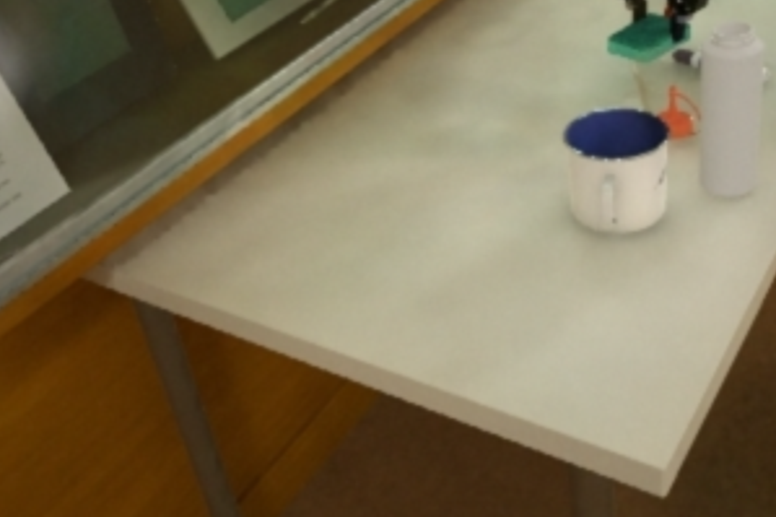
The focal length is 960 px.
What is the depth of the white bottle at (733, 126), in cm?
92.2
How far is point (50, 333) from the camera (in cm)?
115.7
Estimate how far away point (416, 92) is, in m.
1.232
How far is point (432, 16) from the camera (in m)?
1.438
